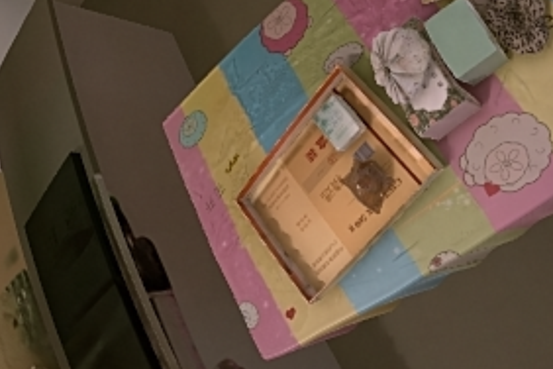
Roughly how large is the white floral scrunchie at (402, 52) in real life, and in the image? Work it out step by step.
Physical size ≈ 10.2 cm
Opposite edges: (401, 27), (401, 102)
Apparent size = 102 - 27 = 75 px
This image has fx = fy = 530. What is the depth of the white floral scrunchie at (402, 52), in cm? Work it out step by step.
Depth = focal length * physical size / apparent size = 530 * 10.2 / 75 = 72.1 cm
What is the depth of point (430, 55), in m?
0.70
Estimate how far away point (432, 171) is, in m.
0.73
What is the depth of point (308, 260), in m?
0.87
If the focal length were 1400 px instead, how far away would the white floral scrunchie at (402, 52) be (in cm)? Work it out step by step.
Depth = focal length * physical size / apparent size = 1400 * 10.2 / 75 = 190.4 cm
